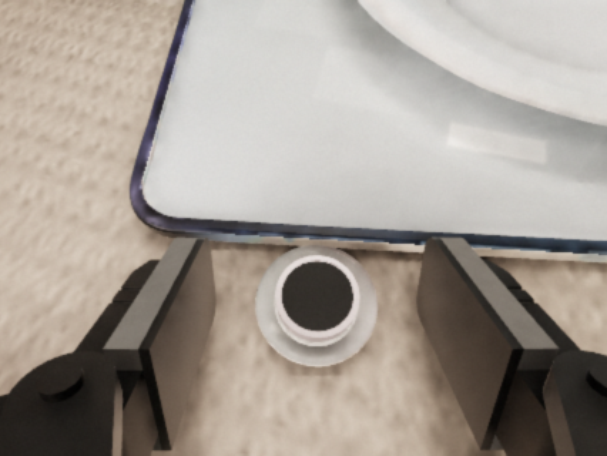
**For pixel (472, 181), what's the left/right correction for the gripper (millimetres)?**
Approximately 44 millimetres right.

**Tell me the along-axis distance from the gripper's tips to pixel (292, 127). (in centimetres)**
Approximately 4.5 centimetres.

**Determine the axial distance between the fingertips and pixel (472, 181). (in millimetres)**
About 29 millimetres, forward only.

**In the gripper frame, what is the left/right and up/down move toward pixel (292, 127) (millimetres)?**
Move the gripper 6 millimetres left and 26 millimetres up.

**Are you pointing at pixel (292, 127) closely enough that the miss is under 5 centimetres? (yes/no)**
yes

